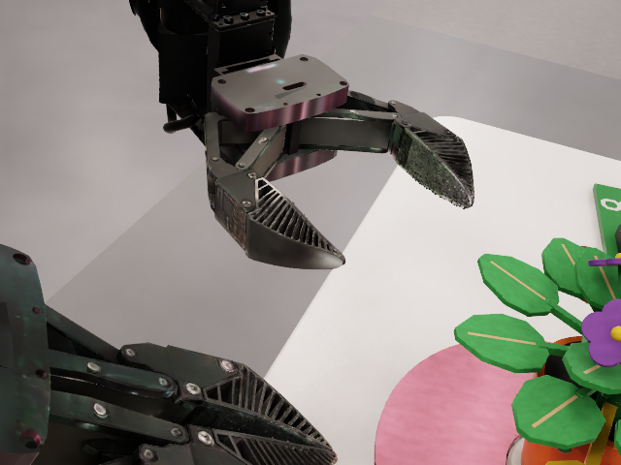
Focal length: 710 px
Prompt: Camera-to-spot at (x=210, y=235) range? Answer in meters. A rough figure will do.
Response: Approximately 1.9 meters.

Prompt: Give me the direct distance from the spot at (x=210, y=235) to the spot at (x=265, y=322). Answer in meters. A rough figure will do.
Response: Estimated: 0.3 meters.

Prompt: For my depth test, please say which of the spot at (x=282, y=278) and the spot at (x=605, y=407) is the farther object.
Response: The spot at (x=282, y=278) is the more distant one.

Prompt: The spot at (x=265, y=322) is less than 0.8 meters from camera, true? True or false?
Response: false

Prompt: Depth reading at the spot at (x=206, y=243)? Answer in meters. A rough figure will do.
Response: Around 1.8 meters.

